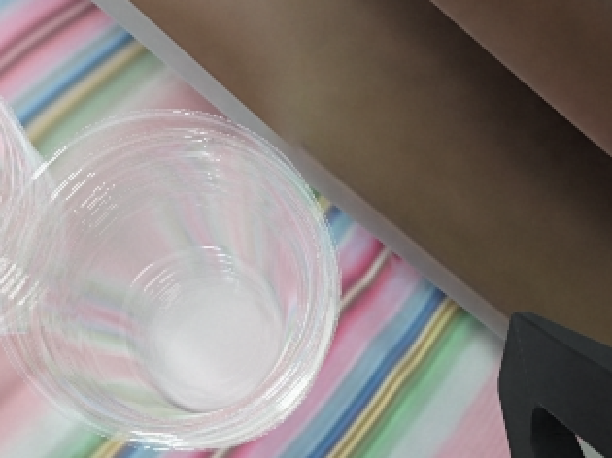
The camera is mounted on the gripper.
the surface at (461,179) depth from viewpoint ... 24.0 centimetres
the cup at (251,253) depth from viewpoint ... 22.3 centimetres
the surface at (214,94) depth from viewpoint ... 29.3 centimetres
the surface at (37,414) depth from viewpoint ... 29.1 centimetres
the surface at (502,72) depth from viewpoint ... 22.5 centimetres
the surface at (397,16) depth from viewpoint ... 23.4 centimetres
